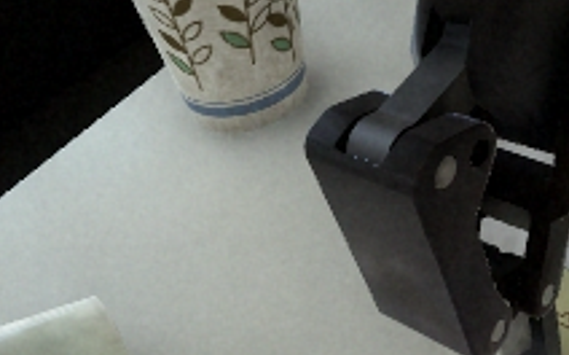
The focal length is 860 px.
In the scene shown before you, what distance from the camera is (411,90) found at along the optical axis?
0.156m

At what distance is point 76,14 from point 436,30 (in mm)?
902

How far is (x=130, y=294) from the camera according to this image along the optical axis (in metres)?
0.330

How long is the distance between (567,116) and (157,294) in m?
0.197

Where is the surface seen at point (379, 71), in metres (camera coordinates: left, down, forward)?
(-0.046, -0.052, 0.417)

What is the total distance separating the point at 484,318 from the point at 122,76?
2.880 ft

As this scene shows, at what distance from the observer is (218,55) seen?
0.369 metres

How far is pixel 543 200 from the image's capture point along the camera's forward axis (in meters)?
0.178

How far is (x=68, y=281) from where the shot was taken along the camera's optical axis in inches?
13.57

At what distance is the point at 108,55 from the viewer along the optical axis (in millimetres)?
1046

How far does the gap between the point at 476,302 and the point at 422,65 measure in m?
0.047

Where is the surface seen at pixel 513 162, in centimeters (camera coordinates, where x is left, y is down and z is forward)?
(-5.0, -0.3, 18.7)

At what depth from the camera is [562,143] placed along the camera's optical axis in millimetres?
172

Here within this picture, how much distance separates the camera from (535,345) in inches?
8.04

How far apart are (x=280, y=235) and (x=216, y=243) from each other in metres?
0.026

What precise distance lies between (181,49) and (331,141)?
0.756 ft

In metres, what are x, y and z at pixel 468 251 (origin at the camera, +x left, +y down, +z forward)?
(-0.034, 0.014, 0.158)

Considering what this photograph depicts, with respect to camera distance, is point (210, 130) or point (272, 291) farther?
point (210, 130)

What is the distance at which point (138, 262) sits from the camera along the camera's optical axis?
344 millimetres
